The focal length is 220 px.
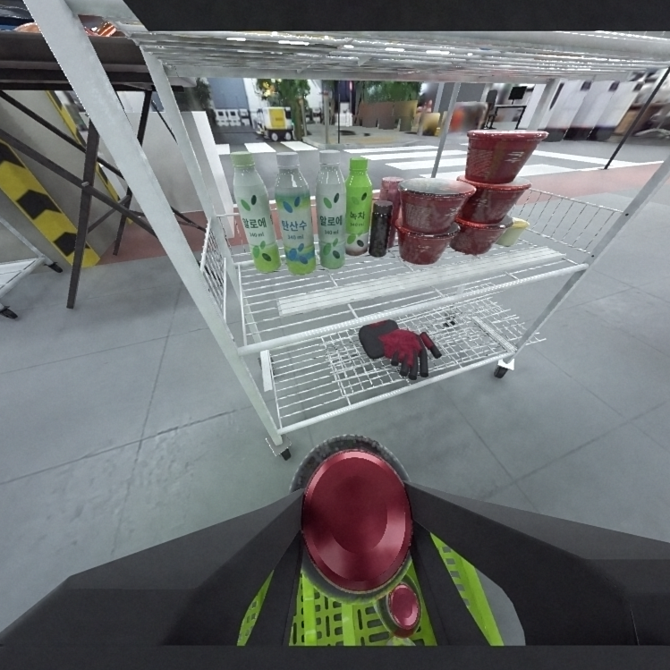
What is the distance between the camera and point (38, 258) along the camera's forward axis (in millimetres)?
1122

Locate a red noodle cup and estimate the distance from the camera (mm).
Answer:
(487, 166), 362 mm

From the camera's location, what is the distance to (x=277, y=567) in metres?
0.07

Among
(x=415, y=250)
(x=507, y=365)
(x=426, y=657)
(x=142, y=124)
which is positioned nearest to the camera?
(x=426, y=657)

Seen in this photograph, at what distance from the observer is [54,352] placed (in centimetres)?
80.6

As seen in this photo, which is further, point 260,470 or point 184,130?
point 260,470

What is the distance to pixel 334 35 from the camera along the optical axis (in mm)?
161

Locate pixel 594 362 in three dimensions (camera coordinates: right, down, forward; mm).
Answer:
(870, 94, 725)

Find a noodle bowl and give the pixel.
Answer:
(419, 253)

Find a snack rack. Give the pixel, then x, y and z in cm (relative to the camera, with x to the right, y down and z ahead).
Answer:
(52,9), at (-13.5, -15.6, 10.8)

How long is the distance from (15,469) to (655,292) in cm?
234.3

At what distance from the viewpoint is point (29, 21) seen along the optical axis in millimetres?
727

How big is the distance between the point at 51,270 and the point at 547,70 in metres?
2.03

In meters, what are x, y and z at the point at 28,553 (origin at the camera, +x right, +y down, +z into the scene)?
(-0.589, 0.422, 0.441)

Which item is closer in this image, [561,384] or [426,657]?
[426,657]

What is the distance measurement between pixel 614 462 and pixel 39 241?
2341mm

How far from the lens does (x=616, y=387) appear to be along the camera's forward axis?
659 millimetres

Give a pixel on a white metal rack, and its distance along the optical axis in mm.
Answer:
[520,258], 448 mm

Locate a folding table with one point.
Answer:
(15, 48)

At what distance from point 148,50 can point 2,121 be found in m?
1.60

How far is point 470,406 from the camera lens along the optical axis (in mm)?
628

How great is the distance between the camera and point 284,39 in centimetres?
17.0
